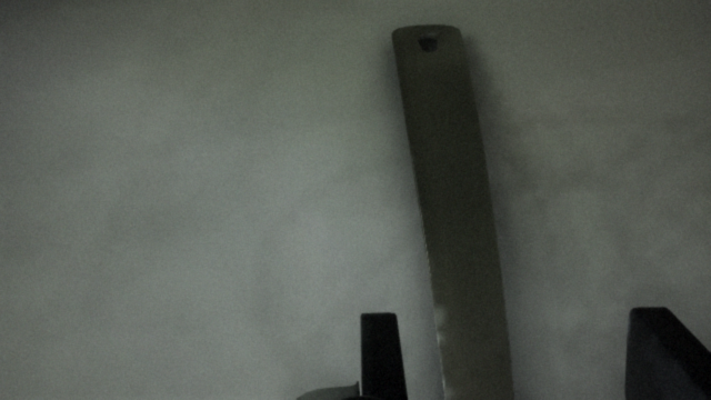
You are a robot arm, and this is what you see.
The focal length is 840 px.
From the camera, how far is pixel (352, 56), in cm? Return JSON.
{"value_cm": 28.7}
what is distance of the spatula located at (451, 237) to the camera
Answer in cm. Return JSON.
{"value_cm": 20.4}
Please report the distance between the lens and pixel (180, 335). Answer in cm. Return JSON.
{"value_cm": 21.1}
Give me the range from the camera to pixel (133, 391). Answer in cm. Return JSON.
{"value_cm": 20.0}
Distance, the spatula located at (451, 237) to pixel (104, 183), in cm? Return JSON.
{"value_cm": 10.7}
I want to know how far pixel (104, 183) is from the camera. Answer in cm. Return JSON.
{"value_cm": 24.7}
